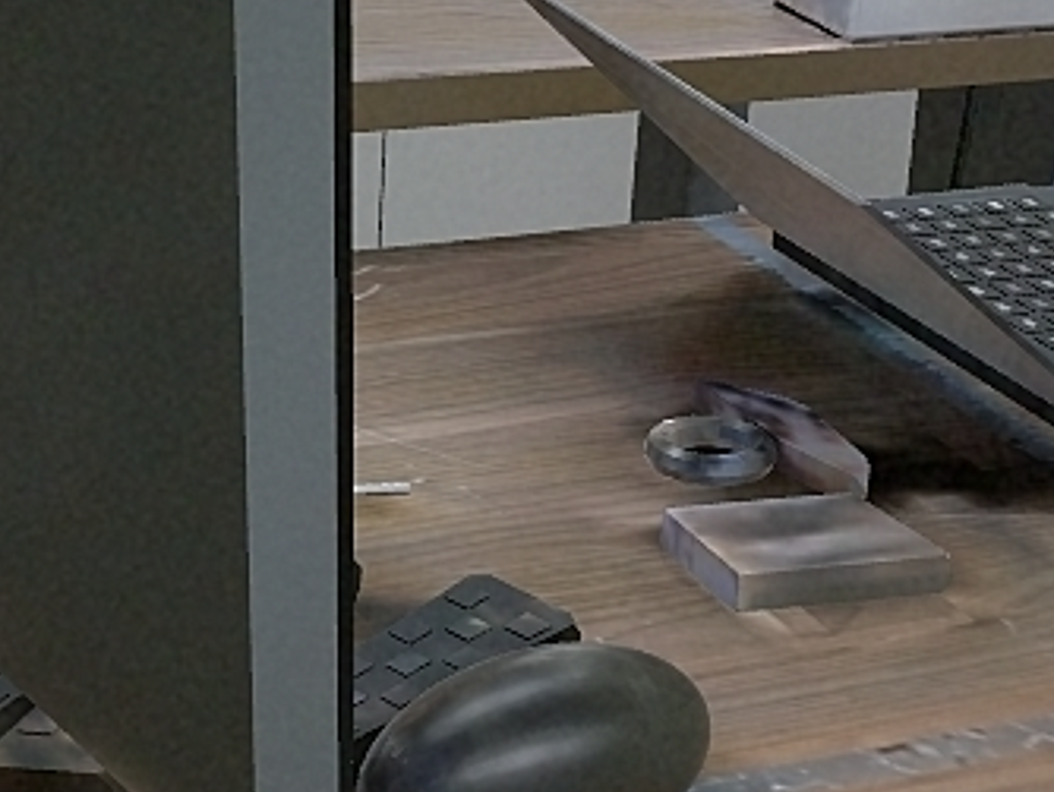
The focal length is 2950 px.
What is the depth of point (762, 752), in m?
0.883
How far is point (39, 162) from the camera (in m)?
0.552
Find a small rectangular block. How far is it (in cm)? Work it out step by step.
Position in the image: (837, 560)
Edges: (678, 562), (930, 540)
Span in the image = √((930 - 678)² + (562 - 540)²) = 253 px
Actual span ≈ 8.6 cm
Distance from the camera = focal length · actual span / span in the image = 2950 · 8.6 / 253 = 100.3 cm
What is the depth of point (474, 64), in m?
1.302
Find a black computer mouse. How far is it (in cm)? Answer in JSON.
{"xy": [560, 790], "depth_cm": 80.8}
